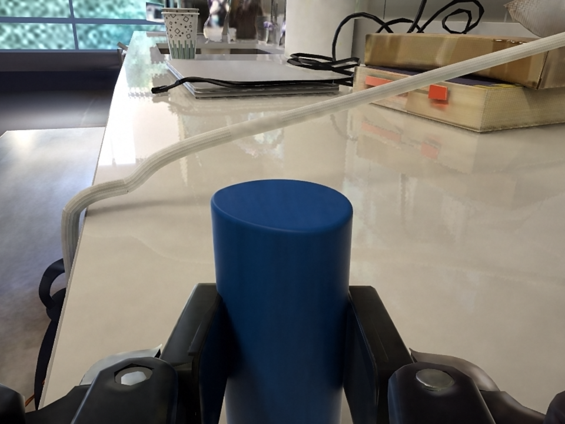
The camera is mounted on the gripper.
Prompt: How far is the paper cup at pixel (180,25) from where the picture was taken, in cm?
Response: ~111.5 centimeters.

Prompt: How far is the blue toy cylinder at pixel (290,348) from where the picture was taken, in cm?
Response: ~9.0 centimeters.

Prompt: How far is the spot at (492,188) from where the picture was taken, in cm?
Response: ~33.7 centimeters.

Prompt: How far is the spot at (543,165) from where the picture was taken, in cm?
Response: ~39.4 centimeters.

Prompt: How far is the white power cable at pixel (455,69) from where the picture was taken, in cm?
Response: ~33.4 centimeters.

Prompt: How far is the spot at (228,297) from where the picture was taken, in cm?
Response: ~9.4 centimeters.

